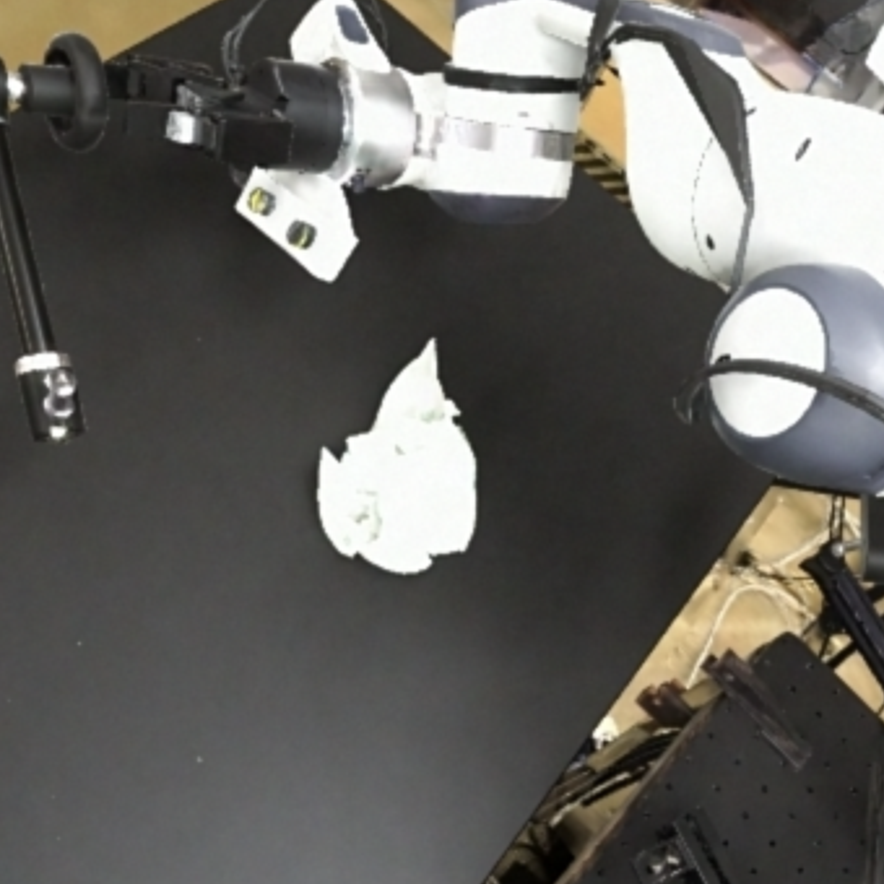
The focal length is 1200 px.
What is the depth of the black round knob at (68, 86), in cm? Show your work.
Physical size: about 5.2 cm
Edge pixels: (44, 62), (106, 124)
Apparent size = sqrt((106 - 44)^2 + (124 - 62)^2) = 88 px
Distance = focal length * physical size / apparent size = 1200 * 5.2 / 88 = 70.9 cm
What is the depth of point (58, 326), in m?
0.921
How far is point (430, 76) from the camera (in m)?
0.906
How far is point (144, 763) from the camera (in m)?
0.804
